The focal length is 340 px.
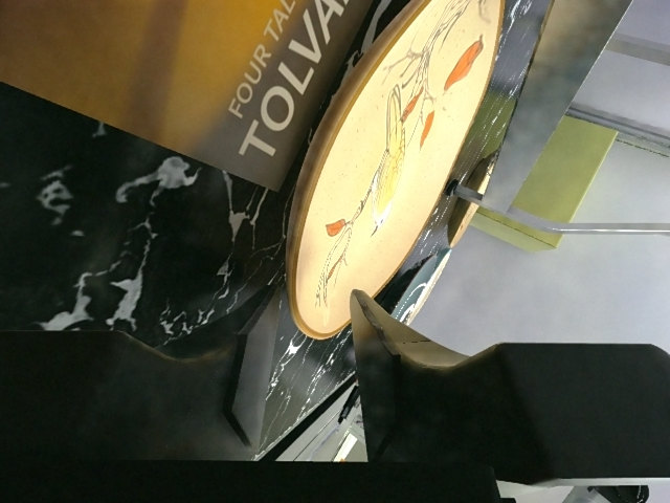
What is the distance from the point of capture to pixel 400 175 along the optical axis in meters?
0.222

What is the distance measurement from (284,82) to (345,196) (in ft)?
0.279

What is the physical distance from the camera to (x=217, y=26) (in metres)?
0.063

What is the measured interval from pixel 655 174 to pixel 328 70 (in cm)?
107.7

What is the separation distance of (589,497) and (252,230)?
74.6 cm

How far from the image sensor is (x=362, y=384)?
122mm

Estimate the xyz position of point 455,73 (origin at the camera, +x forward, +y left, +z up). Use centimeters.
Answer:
(19.9, -7.2, 10.5)

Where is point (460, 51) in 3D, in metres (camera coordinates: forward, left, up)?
(0.186, -0.069, 0.110)

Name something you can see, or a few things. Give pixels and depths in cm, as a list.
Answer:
- teal plate [395,301]: 38.5 cm
- cream plate [353,187]: 16.8 cm
- silver dish rack [555,85]: 20.1 cm

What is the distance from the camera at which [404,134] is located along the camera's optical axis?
7.56 inches

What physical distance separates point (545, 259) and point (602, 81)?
0.428 m

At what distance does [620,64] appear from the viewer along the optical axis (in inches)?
26.32

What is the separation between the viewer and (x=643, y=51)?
16.56 inches

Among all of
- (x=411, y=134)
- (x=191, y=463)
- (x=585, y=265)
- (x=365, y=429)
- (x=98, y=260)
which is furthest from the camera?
(x=585, y=265)

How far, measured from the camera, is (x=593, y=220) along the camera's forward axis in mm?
865

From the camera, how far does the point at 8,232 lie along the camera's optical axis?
0.218 ft

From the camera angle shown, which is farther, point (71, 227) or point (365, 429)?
point (365, 429)

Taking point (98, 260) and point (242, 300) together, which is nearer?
point (98, 260)
